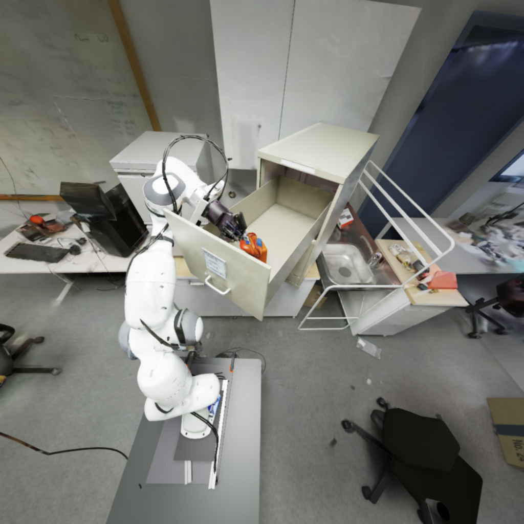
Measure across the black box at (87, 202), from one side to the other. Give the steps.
Real size: about 23.8 cm
Edges: (86, 217), (90, 183)
Size in pixels = sqrt((90 - 86)^2 + (217 - 183)^2) = 34 px
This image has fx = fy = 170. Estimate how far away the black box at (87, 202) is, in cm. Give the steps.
Distance from the camera = focal length * real size / size in pixels = 170 * 23.8 / 34 = 119.0 cm
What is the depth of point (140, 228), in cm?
159.3
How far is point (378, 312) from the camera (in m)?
1.534
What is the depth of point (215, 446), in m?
0.781
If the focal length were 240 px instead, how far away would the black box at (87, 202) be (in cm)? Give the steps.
Distance from the camera = focal length * real size / size in pixels = 240 * 23.8 / 34 = 168.0 cm
